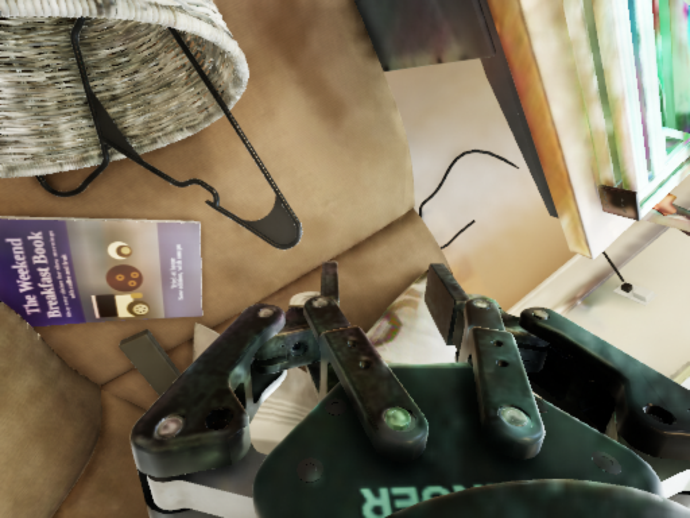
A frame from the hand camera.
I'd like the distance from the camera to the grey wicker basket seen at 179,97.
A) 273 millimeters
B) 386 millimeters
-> B) 386 millimeters
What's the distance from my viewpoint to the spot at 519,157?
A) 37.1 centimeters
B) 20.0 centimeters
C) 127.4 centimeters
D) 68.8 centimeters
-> C) 127.4 centimeters
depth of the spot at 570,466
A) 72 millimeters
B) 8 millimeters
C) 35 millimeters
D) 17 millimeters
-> A) 72 millimeters
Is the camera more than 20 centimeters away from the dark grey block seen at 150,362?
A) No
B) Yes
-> B) Yes
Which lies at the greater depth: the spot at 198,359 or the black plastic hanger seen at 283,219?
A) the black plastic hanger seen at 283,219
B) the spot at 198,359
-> A) the black plastic hanger seen at 283,219
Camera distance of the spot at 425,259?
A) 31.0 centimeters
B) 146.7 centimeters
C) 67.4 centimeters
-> C) 67.4 centimeters
